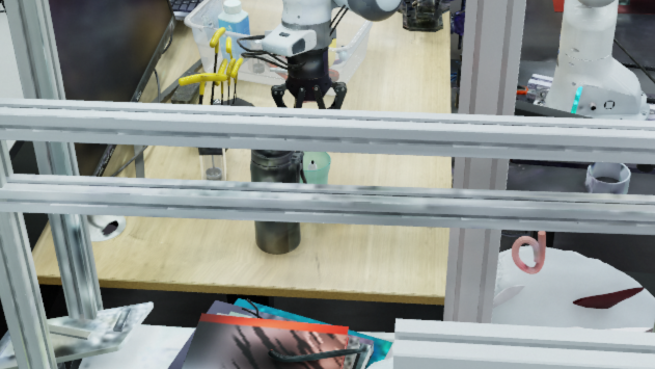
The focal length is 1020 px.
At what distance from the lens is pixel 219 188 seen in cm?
128.8

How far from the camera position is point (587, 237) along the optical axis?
3.068 m

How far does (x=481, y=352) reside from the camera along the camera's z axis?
801 mm

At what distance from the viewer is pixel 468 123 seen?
1.196 metres

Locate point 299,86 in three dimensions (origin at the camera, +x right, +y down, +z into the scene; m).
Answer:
(-0.050, -0.176, 1.830)

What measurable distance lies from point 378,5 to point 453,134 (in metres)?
0.584

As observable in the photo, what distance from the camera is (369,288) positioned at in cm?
176.7

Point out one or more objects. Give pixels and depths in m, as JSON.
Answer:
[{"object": "stacked book", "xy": [242, 362], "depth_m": 1.481}]

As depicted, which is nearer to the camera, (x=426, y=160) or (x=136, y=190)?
(x=136, y=190)

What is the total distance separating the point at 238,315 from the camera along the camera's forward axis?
1623 millimetres

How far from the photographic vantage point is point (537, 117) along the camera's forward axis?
3.923 feet

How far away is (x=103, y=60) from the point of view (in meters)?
2.001

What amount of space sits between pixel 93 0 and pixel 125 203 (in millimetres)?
815

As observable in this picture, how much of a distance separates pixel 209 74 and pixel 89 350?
2.180 feet

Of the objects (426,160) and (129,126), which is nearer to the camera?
(129,126)

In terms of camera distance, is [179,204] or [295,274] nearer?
[179,204]

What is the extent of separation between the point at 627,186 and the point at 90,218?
1.059m

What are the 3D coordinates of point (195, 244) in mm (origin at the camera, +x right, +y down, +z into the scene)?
(-240, 109, 1870)
